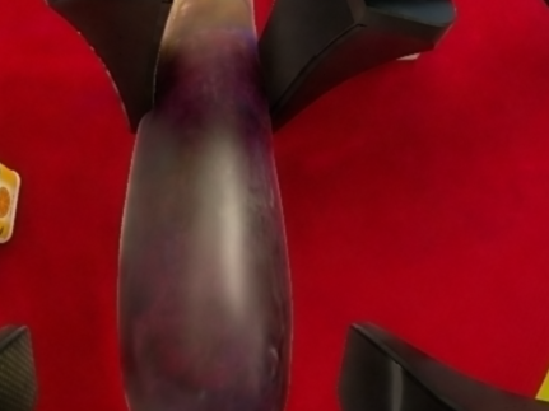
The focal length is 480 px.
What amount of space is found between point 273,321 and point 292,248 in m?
0.151

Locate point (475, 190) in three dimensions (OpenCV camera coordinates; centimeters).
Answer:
(12.4, -0.9, 27.7)

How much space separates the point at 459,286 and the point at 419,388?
0.204 meters

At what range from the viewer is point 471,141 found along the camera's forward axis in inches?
11.11

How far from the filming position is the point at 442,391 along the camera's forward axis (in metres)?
0.075

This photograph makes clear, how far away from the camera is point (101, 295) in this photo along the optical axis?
23.8 centimetres

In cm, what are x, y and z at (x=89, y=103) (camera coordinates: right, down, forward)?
(-10.5, -5.9, 25.6)

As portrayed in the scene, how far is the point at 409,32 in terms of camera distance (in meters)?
0.085

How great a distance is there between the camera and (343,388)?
113 millimetres

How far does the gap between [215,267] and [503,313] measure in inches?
9.07

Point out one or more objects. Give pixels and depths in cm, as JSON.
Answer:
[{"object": "eggplant", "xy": [222, 335], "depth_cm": 9.9}]

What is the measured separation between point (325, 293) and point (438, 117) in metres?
0.128

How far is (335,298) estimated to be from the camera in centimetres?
25.4

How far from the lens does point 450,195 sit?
10.77 inches

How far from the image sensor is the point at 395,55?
0.323 feet
